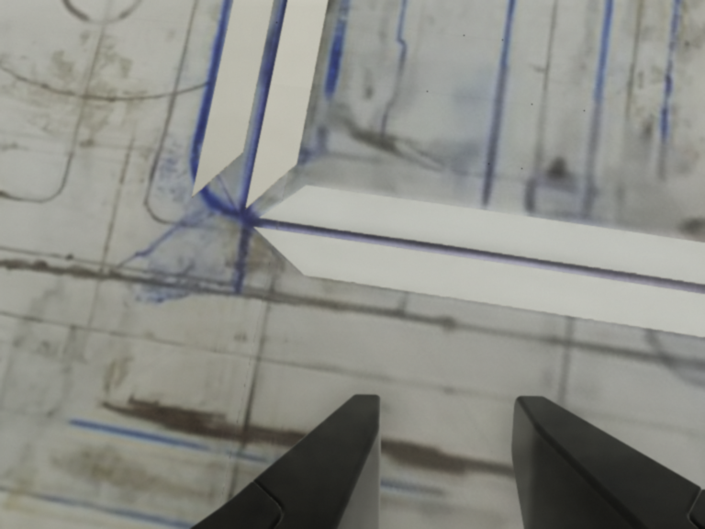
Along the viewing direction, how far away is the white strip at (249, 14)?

Approx. 16.3 centimeters

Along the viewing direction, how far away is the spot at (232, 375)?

Approx. 14.9 centimeters

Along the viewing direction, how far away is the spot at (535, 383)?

Approx. 14.6 centimeters

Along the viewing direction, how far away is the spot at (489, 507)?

Approx. 14.2 centimeters

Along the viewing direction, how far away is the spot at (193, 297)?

Approx. 15.2 centimeters

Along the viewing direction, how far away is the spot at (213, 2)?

Approx. 16.6 centimeters

